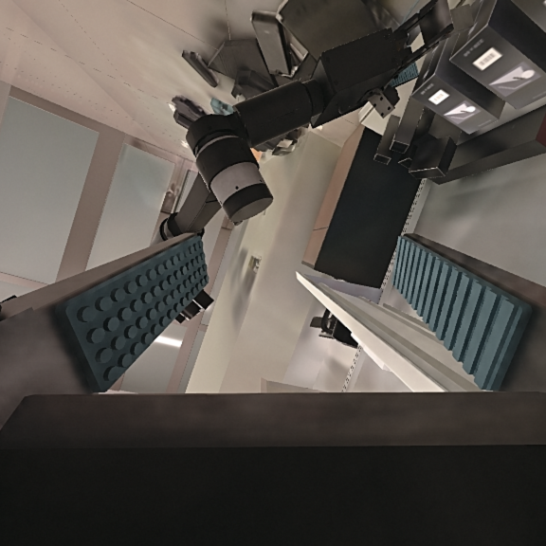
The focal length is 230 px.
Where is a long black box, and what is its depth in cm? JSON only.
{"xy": [504, 145], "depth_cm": 60.7}
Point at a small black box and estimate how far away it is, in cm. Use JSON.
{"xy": [438, 163], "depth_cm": 62.4}
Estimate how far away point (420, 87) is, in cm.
49.9
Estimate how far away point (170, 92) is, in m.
1.468
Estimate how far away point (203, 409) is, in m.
0.022
